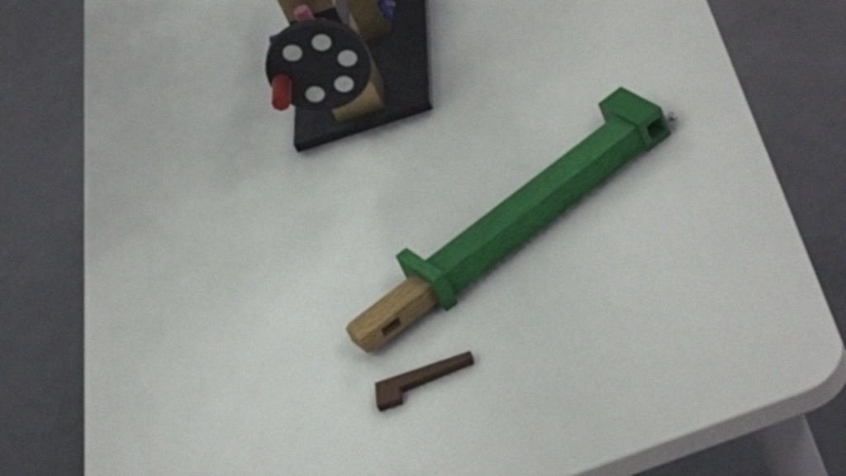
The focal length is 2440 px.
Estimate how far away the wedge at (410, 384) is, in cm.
187.9
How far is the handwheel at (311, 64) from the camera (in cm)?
209.1
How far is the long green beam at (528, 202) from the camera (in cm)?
201.0
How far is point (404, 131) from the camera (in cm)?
214.9
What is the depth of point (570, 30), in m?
2.172
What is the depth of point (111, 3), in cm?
251.7
